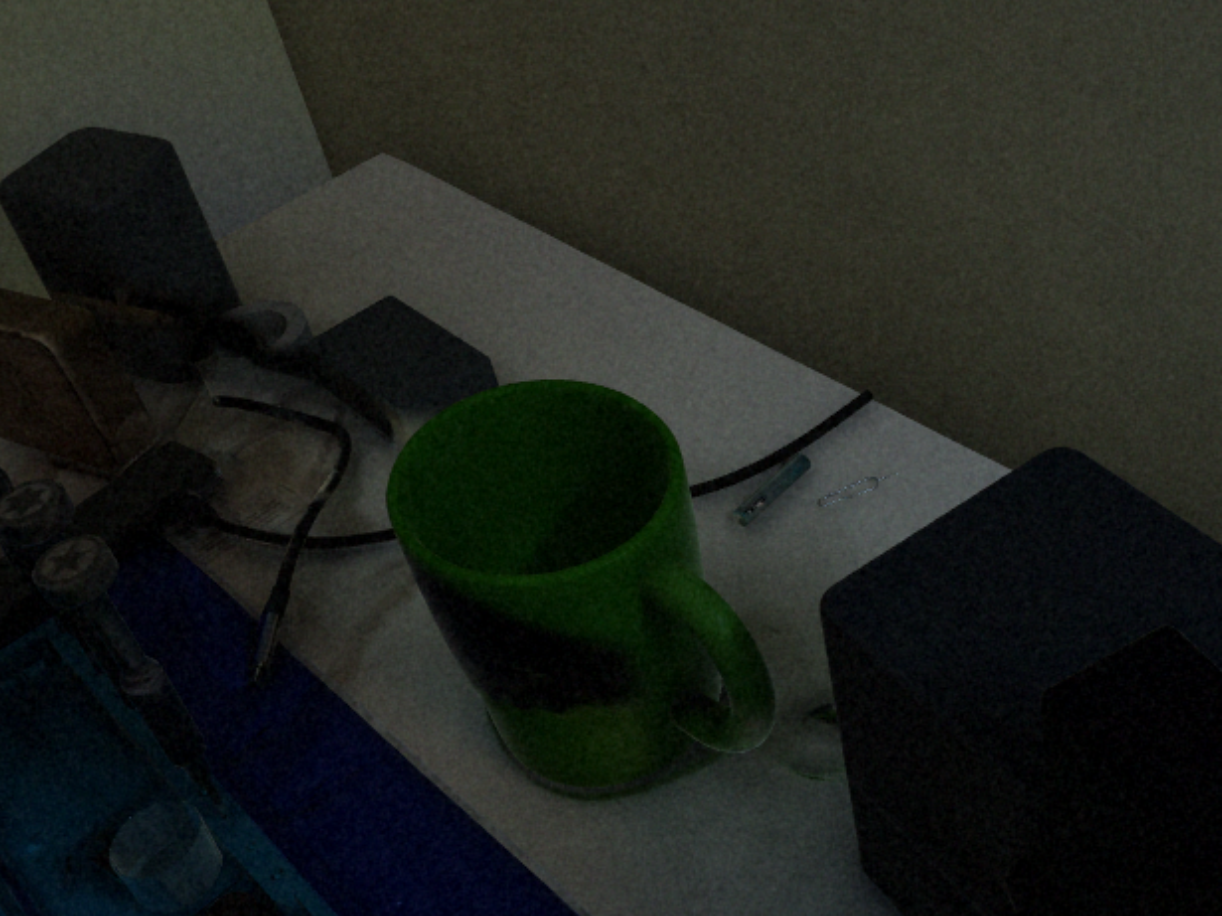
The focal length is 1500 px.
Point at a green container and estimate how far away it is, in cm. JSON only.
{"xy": [575, 529], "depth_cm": 50.2}
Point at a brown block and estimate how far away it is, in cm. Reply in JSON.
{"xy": [62, 350], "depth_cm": 57.9}
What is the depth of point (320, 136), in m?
0.854
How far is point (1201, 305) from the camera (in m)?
0.478
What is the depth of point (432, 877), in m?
0.441
